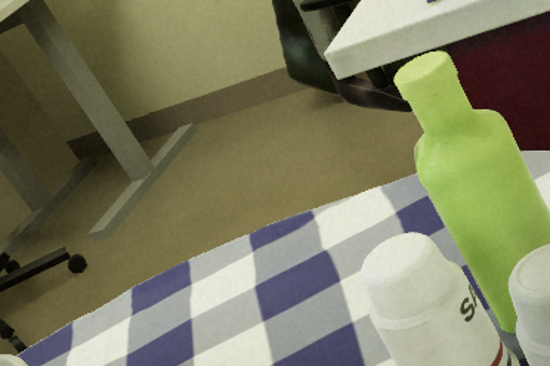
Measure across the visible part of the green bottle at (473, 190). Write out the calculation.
True span ≈ 3.8 cm
Opposite edges: (436, 209), (526, 164)
Span in the image = √((526 - 436)² + (209 - 164)²) = 101 px
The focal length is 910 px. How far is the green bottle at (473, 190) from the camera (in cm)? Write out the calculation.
Distance from the camera = focal length × true span / span in the image = 910 × 3.8 / 101 = 34.2 cm
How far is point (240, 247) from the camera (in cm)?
57.3
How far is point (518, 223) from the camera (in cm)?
34.9
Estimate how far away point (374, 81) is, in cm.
161.2
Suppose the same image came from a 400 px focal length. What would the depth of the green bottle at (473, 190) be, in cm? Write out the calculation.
Distance from the camera = focal length × true span / span in the image = 400 × 3.8 / 101 = 15.0 cm
